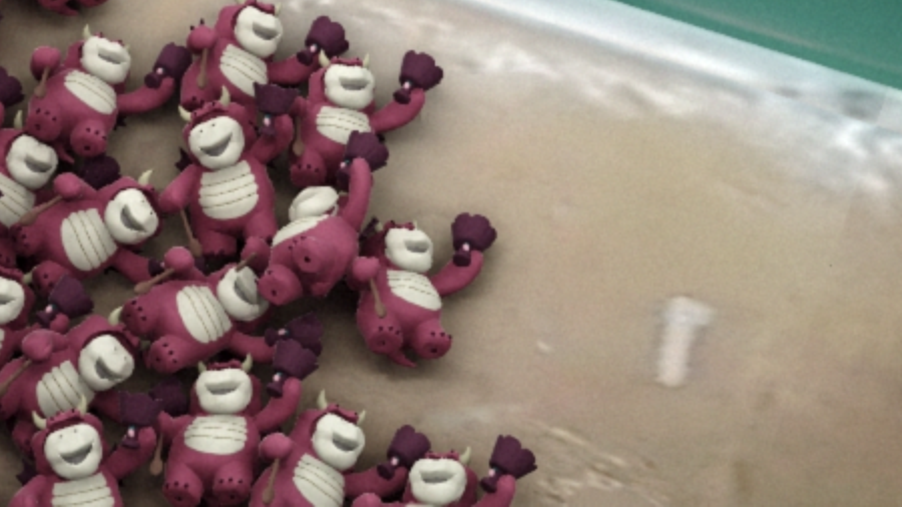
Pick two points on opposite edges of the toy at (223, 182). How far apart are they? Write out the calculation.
True size ≈ 7.8 cm
Edge pixels: (211, 260), (236, 102)
Size in pixels = √((236 - 211)² + (260 - 102)²) = 160 px
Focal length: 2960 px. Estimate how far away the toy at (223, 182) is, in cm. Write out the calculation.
Distance from the camera = focal length × true size / size in pixels = 2960 × 7.8 / 160 = 144.3 cm
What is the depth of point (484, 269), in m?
1.450
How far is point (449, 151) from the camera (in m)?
1.483
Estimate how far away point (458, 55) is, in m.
1.511
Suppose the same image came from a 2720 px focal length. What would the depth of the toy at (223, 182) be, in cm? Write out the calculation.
Distance from the camera = focal length × true size / size in pixels = 2720 × 7.8 / 160 = 132.6 cm
